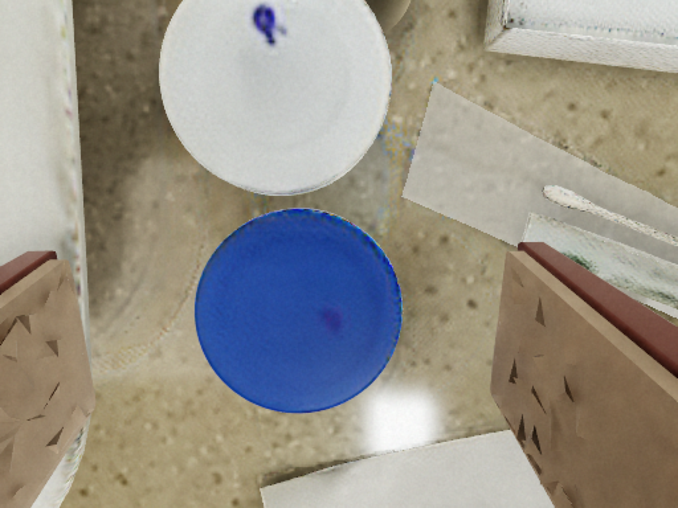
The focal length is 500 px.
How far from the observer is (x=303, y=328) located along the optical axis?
9.6cm

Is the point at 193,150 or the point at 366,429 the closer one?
the point at 193,150

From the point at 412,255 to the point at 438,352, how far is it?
0.101 feet

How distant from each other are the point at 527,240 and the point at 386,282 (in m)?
0.07

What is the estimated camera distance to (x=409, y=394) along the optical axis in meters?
0.15

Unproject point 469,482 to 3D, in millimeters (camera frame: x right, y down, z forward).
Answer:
(40, 70, 156)

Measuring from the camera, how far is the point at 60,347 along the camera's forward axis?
6.0 centimetres

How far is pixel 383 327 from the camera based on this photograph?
3.81 inches

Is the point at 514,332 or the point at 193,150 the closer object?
the point at 514,332

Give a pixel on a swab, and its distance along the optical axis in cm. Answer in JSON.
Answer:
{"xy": [562, 195], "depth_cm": 14.6}

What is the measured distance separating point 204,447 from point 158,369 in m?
0.03

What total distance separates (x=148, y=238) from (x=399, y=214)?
73 millimetres

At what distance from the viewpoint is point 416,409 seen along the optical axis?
0.15 meters

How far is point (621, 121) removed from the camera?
5.90 inches

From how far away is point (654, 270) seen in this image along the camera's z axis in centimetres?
15.1

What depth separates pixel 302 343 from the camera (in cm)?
9.6

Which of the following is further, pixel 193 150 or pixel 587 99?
pixel 587 99

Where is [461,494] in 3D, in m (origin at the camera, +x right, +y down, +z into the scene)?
(0.038, 0.074, 0.156)
